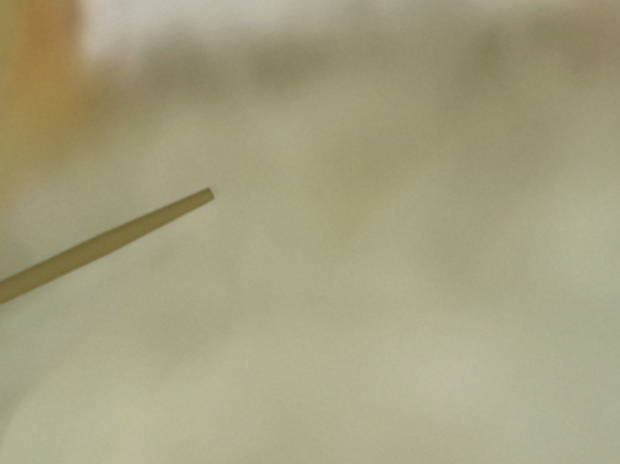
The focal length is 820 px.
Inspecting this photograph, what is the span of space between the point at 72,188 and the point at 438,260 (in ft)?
0.21

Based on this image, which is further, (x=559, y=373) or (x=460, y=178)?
(x=559, y=373)

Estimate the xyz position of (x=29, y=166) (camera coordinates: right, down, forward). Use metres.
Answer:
(-0.045, -0.011, 0.133)

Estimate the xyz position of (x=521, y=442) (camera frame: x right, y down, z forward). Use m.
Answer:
(0.044, 0.044, 0.173)

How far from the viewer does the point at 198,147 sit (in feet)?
0.44

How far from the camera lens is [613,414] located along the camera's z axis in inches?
6.75

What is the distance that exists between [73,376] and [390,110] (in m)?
0.08

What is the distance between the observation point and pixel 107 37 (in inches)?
4.82

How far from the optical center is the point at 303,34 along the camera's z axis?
0.412 ft

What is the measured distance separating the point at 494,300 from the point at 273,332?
0.138ft

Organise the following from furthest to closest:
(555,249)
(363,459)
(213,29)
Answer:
(363,459) > (555,249) > (213,29)

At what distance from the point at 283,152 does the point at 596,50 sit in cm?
5.2

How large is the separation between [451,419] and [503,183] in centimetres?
5.4

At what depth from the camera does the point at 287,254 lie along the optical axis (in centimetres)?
14.7

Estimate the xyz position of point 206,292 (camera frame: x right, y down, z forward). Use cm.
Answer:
(-1.9, 1.1, 15.0)

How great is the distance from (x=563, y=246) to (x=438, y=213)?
0.081ft

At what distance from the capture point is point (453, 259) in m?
0.15

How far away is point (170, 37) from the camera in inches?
4.86

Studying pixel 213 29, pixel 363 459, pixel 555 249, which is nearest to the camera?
pixel 213 29

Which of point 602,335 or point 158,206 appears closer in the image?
point 158,206

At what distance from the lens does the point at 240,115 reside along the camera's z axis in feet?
0.43

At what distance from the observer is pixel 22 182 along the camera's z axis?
13.4cm
